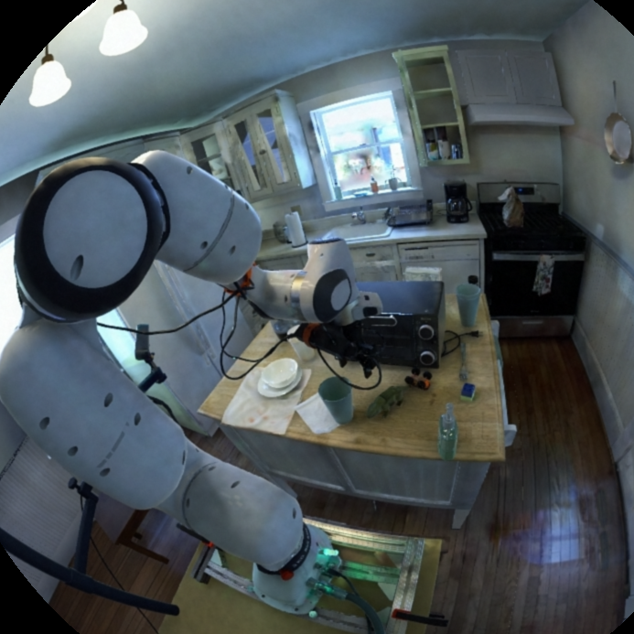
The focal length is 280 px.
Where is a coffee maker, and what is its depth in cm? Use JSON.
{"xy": [453, 191], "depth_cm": 192.1}
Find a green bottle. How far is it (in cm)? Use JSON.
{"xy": [445, 436], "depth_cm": 54.4}
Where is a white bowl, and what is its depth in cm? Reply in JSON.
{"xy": [275, 371], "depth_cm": 100.2}
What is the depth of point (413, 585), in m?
0.372
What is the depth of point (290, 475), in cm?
111.5
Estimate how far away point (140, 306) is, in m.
1.413
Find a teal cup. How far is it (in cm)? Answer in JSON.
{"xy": [329, 389], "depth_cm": 75.8}
